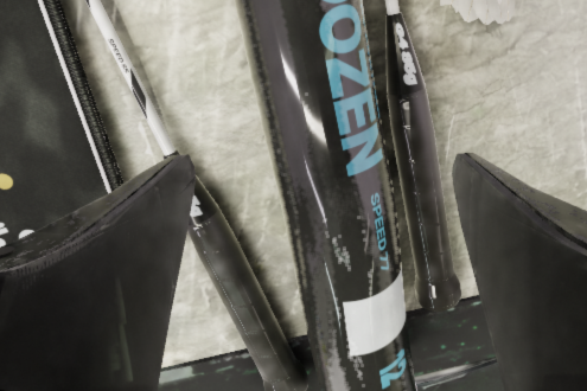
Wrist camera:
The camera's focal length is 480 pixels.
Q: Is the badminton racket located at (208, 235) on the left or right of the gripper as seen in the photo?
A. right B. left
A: B. left
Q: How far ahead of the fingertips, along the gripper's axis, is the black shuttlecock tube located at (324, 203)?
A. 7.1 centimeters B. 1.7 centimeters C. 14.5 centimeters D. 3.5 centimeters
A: D. 3.5 centimeters
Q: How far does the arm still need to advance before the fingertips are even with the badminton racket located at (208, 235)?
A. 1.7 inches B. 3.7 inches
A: A. 1.7 inches
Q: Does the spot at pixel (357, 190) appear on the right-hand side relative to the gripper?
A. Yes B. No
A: A. Yes
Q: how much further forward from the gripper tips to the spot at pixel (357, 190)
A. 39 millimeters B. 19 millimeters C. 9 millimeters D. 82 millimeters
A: A. 39 millimeters
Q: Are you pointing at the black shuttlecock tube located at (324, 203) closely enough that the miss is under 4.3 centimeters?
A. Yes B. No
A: B. No
